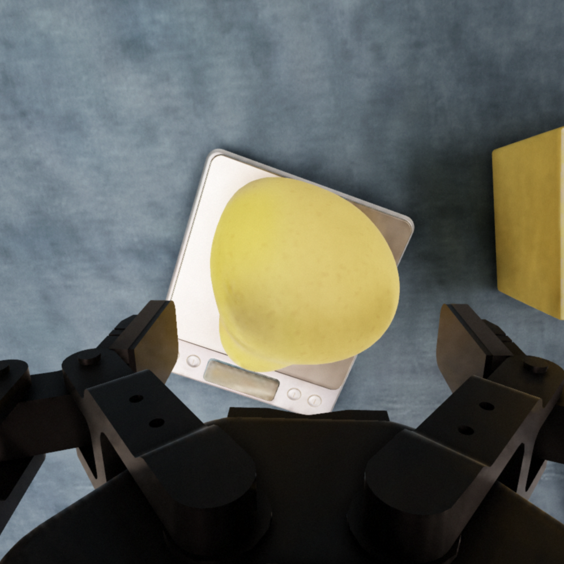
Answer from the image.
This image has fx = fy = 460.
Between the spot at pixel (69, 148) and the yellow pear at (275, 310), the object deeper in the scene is the spot at pixel (69, 148).
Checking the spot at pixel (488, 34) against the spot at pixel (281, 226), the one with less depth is the spot at pixel (281, 226).
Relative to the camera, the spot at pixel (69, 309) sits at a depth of 258 mm.
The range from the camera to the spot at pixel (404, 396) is 268 mm.
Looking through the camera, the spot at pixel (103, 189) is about 236 mm away.
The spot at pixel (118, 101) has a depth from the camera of 221 mm.
